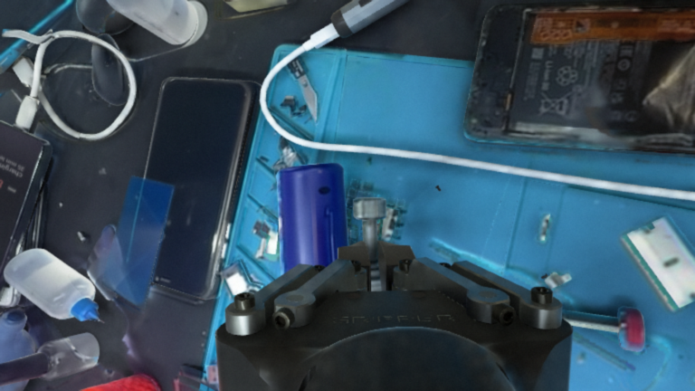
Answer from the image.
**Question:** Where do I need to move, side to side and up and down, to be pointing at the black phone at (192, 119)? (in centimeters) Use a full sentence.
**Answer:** Aiming the tool tip at the black phone at (192, 119) without moving forward requires 12.1cm left and 6.2cm up.

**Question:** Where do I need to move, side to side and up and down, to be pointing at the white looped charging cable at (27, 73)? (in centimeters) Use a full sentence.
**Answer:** Aiming the tool tip at the white looped charging cable at (27, 73) without moving forward requires 27.5cm left and 9.9cm up.

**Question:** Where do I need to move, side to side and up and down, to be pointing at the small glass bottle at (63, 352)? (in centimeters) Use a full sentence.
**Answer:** Aiming the tool tip at the small glass bottle at (63, 352) without moving forward requires 21.5cm left and 10.2cm down.

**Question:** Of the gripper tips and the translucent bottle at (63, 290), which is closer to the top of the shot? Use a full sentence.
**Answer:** The gripper tips are closer to the top edge than the translucent bottle at (63, 290).

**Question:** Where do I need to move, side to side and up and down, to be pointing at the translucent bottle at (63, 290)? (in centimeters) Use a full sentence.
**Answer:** Aiming the tool tip at the translucent bottle at (63, 290) without moving forward requires 22.0cm left and 6.2cm down.

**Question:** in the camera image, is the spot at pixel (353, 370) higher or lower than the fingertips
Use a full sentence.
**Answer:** In the camera image, the spot at pixel (353, 370) appears lower than the fingertips.

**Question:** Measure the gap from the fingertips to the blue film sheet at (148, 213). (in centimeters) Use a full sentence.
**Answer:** The distance separating the blue film sheet at (148, 213) from the fingertips is 17.9cm.

